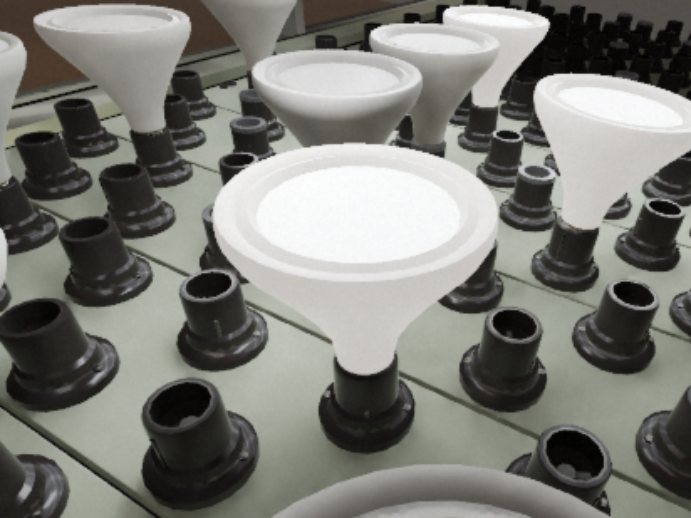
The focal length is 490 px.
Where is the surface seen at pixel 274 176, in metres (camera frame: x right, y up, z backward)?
(-0.029, 0.036, -0.241)

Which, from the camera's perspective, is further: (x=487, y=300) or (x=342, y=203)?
(x=487, y=300)

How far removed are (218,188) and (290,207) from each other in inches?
13.89

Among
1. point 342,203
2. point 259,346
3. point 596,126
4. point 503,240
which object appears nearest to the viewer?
point 342,203

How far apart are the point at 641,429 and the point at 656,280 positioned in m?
0.185

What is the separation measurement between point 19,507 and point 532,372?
0.279 metres

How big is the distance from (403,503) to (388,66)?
0.357 m

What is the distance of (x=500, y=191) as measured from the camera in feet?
1.783

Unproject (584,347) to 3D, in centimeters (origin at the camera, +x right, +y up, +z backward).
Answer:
(17.5, -6.4, -32.3)

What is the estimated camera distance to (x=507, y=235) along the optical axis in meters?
0.464

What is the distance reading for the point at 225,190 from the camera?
0.743ft

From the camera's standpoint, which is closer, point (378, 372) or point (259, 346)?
point (378, 372)

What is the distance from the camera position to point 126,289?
16.00 inches

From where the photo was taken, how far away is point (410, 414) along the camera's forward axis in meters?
0.288

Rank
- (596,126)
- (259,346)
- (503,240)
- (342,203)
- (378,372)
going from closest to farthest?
(342,203), (378,372), (596,126), (259,346), (503,240)

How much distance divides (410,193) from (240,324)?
0.167 meters

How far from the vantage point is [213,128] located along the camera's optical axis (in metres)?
0.698

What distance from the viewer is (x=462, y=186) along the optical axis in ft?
0.753

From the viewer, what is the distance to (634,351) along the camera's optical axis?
12.10 inches

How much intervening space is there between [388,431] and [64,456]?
7.08 inches

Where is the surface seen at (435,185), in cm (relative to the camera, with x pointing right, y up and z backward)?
(4.6, 3.5, -23.9)

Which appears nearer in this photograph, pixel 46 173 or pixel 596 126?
pixel 596 126

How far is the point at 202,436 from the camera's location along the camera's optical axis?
249 millimetres
